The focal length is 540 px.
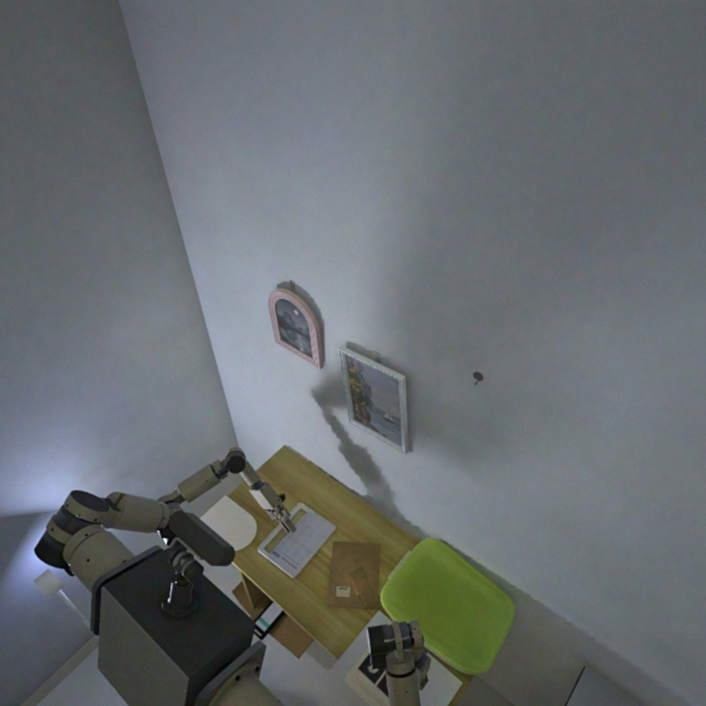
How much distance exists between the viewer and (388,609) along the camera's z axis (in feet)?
5.172

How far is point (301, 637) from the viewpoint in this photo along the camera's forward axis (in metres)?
2.180

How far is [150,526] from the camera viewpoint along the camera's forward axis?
4.960 ft

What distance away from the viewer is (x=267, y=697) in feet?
3.483

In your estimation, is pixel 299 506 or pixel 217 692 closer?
pixel 217 692

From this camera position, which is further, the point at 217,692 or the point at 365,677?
the point at 365,677

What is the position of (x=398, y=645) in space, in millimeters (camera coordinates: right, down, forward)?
(100, 644, 1189)

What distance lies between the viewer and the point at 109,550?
1282 millimetres

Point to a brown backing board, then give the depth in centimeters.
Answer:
(349,584), 170.7 centimeters

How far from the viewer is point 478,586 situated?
1.621m

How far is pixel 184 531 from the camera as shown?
110.1 centimetres

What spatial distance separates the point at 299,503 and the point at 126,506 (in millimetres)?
642

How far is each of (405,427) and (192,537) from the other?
0.640 m

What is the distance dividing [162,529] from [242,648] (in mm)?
529

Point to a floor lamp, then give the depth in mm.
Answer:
(46, 586), 1668 mm

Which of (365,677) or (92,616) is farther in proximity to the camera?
(365,677)

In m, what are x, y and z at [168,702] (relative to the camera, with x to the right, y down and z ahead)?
(-0.366, 0.694, 1.073)

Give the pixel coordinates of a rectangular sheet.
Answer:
[313, 523]

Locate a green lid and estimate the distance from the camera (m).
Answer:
(445, 582), 1.634 m

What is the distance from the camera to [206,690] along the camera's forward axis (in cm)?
101.5

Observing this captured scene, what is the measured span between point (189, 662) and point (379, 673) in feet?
2.259
